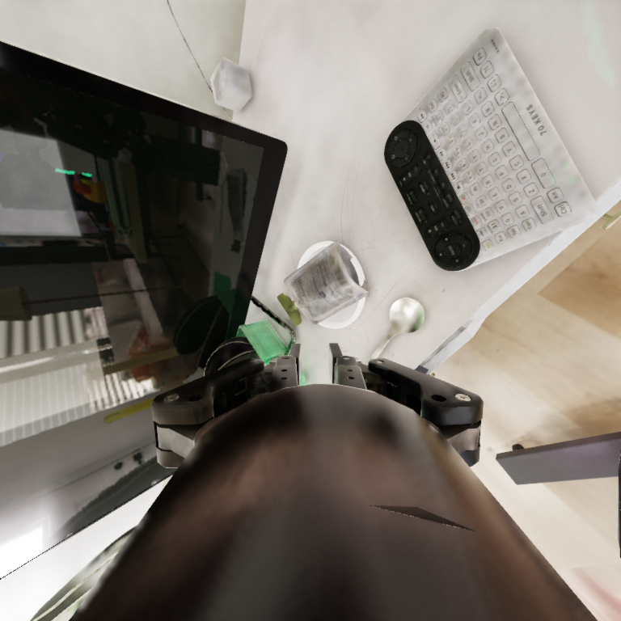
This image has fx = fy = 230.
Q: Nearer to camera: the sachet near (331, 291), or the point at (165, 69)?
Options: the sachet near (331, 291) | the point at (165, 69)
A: the sachet near (331, 291)
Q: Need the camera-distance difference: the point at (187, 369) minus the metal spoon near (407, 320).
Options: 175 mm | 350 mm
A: 175 mm
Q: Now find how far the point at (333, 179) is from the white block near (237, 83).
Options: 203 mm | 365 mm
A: 203 mm
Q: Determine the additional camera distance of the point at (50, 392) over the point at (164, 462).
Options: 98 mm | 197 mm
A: 197 mm
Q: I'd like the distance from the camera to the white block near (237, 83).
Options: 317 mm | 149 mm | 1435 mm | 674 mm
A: 317 mm
